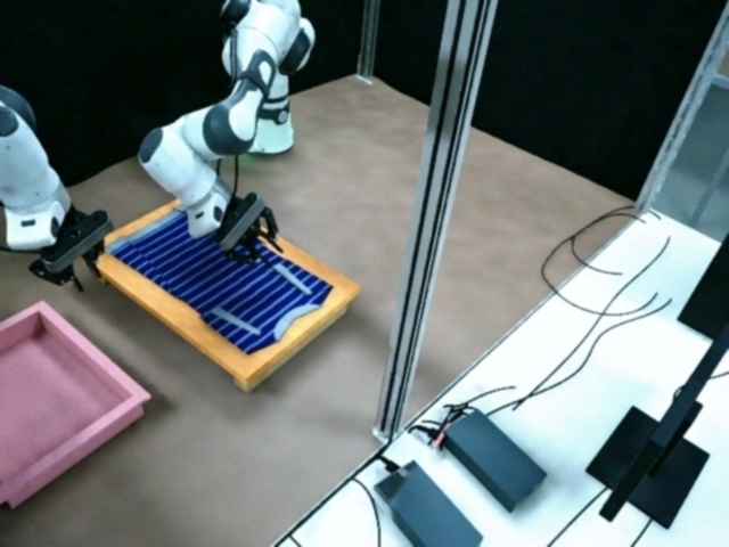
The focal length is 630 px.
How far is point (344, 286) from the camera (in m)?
1.44
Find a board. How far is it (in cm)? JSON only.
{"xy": [168, 312], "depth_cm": 133.1}
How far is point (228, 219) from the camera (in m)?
1.21
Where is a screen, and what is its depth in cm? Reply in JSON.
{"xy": [641, 459], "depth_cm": 95.6}
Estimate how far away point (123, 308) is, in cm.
144.2
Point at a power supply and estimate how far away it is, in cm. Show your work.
Location: (445, 527)
Edge pixels: (404, 535), (447, 496)
Span in the image = √((447 - 404)² + (535 - 496)²) = 58 px
Actual span ≈ 10.0 cm
Distance from the camera = focal length × actual span / span in the image = 630 × 10.0 / 58 = 108.6 cm
